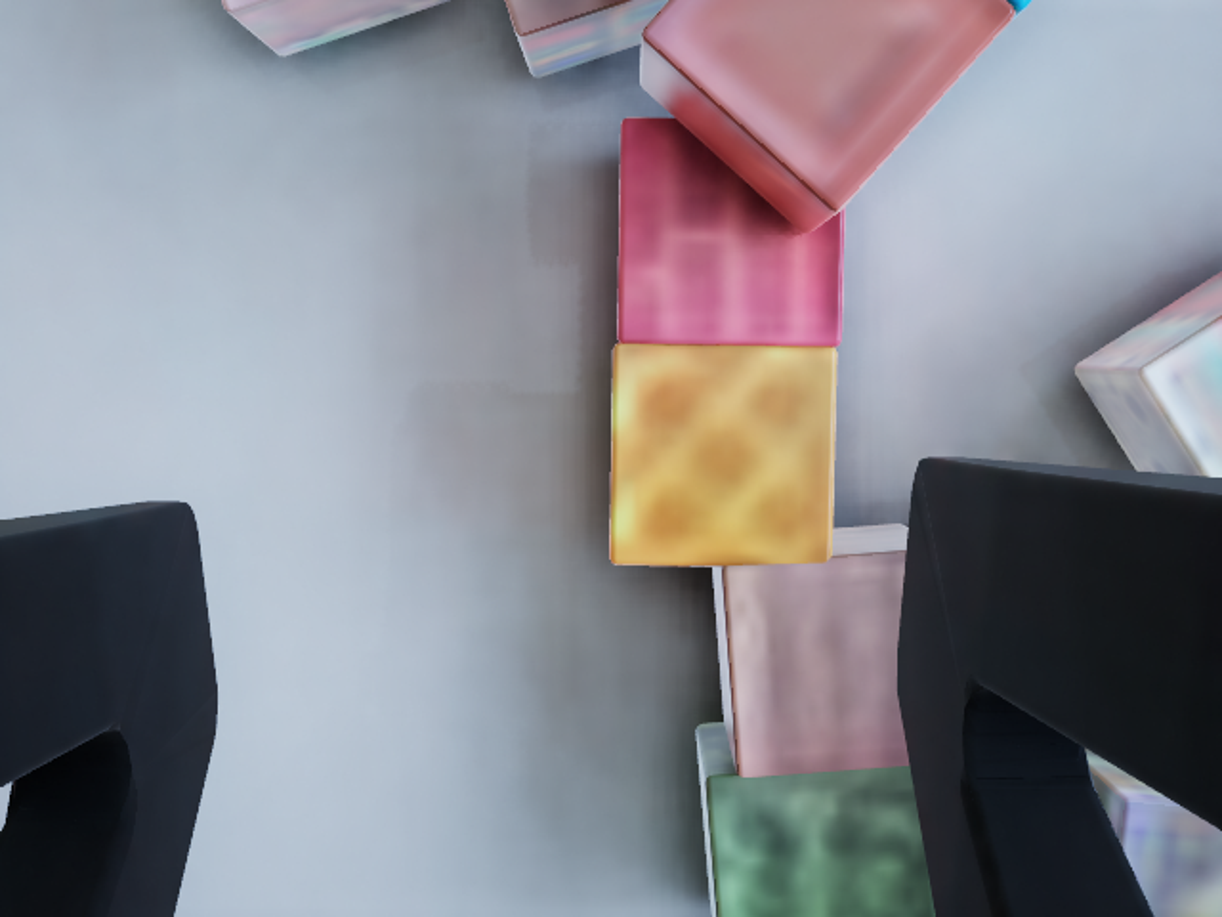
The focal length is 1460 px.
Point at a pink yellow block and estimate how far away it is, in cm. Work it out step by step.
Position in the image: (692, 321)
Opposite edges: (618, 340), (836, 347)
Span in the image = sqrt((836 - 618)^2 + (347 - 340)^2) = 218 px
True span: about 2.0 cm
Distance = focal length * true span / span in the image = 1460 * 2.0 / 218 = 13.4 cm
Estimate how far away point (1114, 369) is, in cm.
13.7
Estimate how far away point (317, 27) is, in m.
0.143
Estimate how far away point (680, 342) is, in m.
0.131
